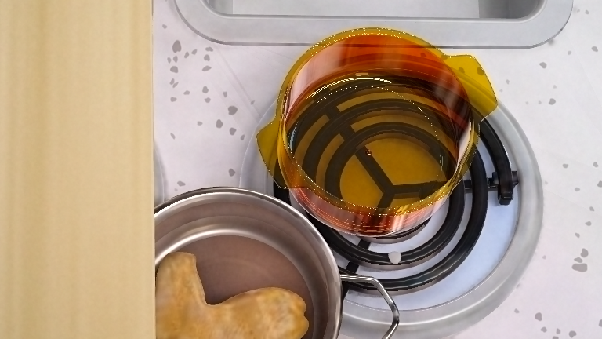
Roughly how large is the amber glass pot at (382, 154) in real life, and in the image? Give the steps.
Real size ≈ 8.9 cm
Edge pixels: (326, 225), (419, 37)
Size in pixels = √((419 - 326)² + (225 - 37)²) = 210 px
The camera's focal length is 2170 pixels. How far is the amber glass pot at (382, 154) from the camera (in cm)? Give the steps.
Distance from the camera = focal length × real size / size in pixels = 2170 × 8.9 / 210 = 92.0 cm
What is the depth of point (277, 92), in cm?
97.0
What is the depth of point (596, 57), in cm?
99.0
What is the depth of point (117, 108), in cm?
47.1
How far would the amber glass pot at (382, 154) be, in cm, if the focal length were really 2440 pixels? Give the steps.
Distance from the camera = focal length × real size / size in pixels = 2440 × 8.9 / 210 = 103.4 cm
